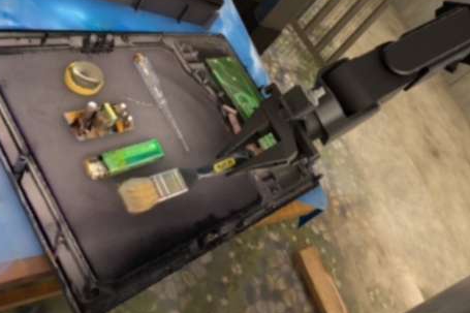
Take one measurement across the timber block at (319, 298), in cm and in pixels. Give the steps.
Physical size: about 11.3 cm
Opposite edges: (309, 304), (336, 291)
Size in pixels = sqrt((336 - 309)^2 + (304 - 291)^2) = 30 px
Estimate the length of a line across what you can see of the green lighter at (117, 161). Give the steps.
Physical size: about 8.4 cm
Opposite edges: (86, 170), (161, 149)
Size in pixels = sqrt((161 - 86)^2 + (170 - 149)^2) = 78 px
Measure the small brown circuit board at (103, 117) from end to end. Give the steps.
Physical size: about 6.1 cm
Opposite edges: (69, 125), (127, 112)
Size in pixels = sqrt((127 - 69)^2 + (125 - 112)^2) = 59 px
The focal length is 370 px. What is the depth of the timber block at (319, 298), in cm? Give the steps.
Distance = focal length * physical size / size in pixels = 370 * 11.3 / 30 = 139.4 cm
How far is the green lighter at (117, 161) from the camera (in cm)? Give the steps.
Distance = focal length * physical size / size in pixels = 370 * 8.4 / 78 = 39.8 cm
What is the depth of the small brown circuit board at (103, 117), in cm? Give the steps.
Distance = focal length * physical size / size in pixels = 370 * 6.1 / 59 = 38.3 cm
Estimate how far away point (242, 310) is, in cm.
115.7
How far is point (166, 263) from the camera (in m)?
0.376
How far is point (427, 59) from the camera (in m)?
0.442
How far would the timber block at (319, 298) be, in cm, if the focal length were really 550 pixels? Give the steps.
Distance = focal length * physical size / size in pixels = 550 * 11.3 / 30 = 207.2 cm
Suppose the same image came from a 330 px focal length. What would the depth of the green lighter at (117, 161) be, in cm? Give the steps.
Distance = focal length * physical size / size in pixels = 330 * 8.4 / 78 = 35.5 cm
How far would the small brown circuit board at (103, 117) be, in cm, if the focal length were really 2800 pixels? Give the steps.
Distance = focal length * physical size / size in pixels = 2800 * 6.1 / 59 = 289.5 cm
